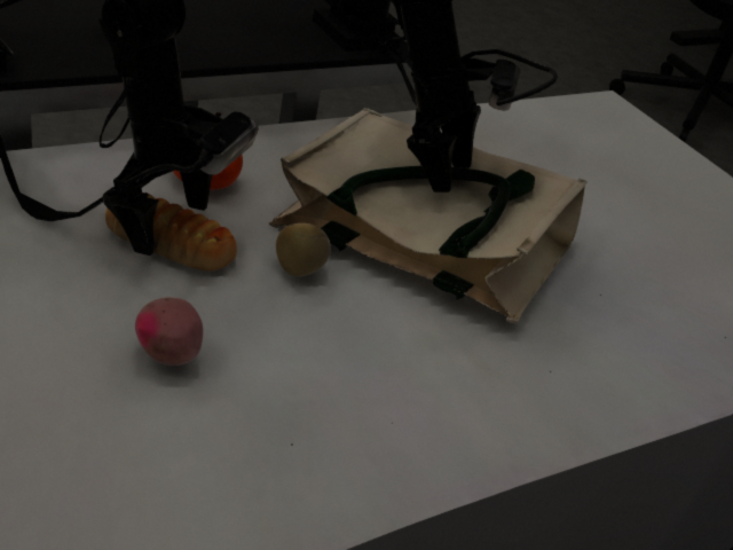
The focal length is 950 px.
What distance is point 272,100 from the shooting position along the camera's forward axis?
9.695 ft

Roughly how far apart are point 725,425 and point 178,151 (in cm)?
63.3

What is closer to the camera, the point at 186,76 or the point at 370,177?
the point at 370,177

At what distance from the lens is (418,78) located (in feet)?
3.475

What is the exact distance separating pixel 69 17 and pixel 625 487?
3.003ft

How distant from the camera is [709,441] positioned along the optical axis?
3.261ft

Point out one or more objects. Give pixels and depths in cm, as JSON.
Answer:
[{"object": "brown potato", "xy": [307, 253], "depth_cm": 99.8}, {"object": "beige bag", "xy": [459, 233], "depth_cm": 104.8}, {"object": "peach", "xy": [173, 317], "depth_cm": 85.4}]

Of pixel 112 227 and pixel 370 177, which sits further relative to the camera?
pixel 370 177

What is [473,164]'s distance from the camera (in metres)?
1.185

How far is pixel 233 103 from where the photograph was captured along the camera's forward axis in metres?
2.891

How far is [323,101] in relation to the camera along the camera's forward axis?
301.3 cm

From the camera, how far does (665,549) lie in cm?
112.6

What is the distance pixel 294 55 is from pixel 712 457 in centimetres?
74.0

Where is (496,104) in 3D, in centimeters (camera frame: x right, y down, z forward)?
(13.9, -18.1, 101.4)

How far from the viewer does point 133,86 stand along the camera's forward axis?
92.1 cm

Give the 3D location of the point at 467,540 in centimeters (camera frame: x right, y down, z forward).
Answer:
(9.2, 24.0, 86.1)

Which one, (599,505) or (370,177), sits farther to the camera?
(370,177)

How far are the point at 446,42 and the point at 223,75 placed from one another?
0.334 m
